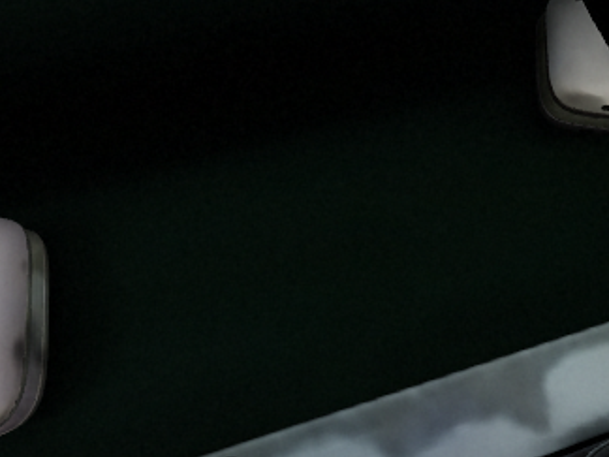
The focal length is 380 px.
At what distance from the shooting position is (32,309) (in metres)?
0.179

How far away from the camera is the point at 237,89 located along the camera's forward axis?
0.819 feet

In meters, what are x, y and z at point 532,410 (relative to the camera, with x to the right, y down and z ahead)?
(0.102, 0.080, 0.164)

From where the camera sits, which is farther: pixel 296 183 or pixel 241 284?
pixel 296 183

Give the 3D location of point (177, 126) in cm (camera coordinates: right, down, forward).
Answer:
(-7.8, -6.4, 24.0)

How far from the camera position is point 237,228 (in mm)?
211

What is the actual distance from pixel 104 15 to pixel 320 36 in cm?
15.9

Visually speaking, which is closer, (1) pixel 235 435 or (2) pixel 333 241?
(1) pixel 235 435

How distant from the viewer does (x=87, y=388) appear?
0.184 m

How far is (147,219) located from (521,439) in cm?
21.2

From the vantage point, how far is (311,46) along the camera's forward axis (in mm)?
262

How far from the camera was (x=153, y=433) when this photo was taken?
175 mm

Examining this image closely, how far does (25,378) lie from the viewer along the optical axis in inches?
6.44

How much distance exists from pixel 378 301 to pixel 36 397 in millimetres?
157

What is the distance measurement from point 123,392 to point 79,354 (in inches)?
1.16

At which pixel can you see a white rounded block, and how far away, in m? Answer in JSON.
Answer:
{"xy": [551, 110], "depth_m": 0.210}

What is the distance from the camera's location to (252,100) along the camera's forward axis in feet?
0.805
